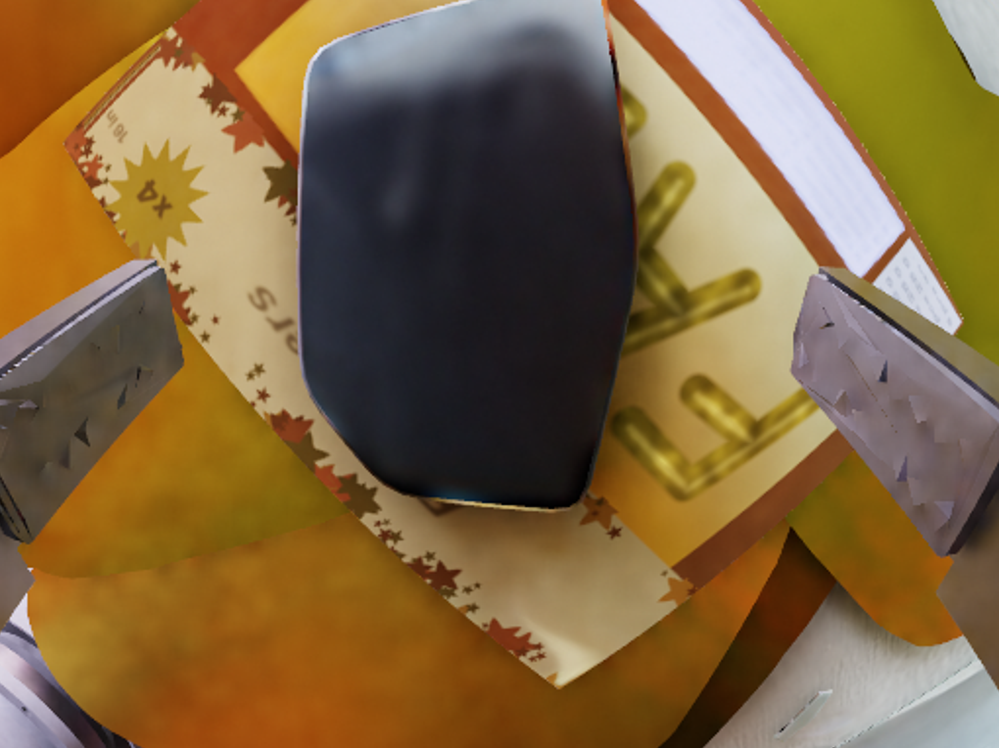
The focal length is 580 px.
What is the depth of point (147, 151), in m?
0.119
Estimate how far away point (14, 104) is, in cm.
12.0
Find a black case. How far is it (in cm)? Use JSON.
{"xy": [400, 192], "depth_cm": 10.6}
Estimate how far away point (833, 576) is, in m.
0.150
